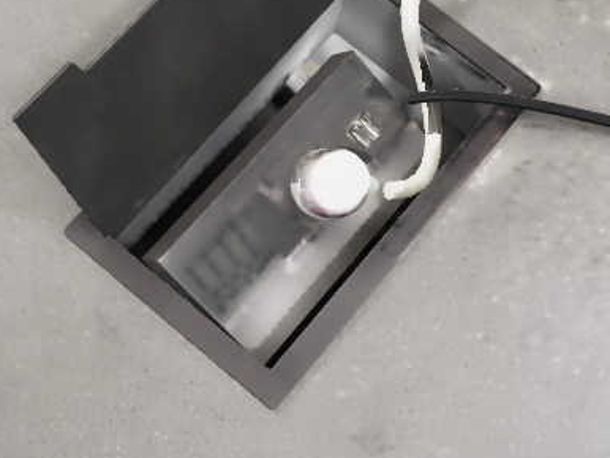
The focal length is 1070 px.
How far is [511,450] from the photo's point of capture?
51.5cm

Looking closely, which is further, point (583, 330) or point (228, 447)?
point (583, 330)

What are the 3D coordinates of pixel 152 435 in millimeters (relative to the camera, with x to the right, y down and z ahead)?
(-71, 96, 500)

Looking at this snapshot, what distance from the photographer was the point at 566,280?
0.544 m

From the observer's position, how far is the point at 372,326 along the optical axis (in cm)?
52.7

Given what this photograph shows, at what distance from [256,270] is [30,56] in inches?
6.39

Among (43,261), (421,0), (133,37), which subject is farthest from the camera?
(421,0)

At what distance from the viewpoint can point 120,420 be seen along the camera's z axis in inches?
19.70

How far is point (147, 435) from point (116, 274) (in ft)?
0.259

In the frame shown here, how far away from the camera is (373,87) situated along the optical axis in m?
0.579

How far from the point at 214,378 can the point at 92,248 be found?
8.7 cm

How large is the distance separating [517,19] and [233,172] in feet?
0.593

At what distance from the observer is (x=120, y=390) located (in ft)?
1.656

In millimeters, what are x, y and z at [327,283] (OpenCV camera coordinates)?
(12, 29, 567)

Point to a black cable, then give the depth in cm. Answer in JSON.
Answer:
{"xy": [522, 100], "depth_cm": 56.0}

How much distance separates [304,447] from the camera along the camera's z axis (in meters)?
0.505

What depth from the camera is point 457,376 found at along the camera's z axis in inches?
20.60
